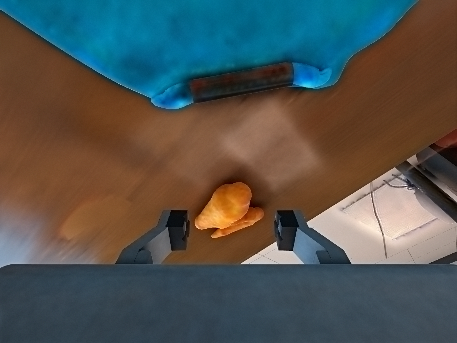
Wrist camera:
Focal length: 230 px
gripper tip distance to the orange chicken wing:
1 centimeter
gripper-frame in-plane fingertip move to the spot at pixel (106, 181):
left 8 centimeters and up 2 centimeters
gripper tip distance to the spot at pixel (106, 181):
8 centimeters
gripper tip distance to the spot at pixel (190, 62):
9 centimeters
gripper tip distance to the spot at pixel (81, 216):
11 centimeters
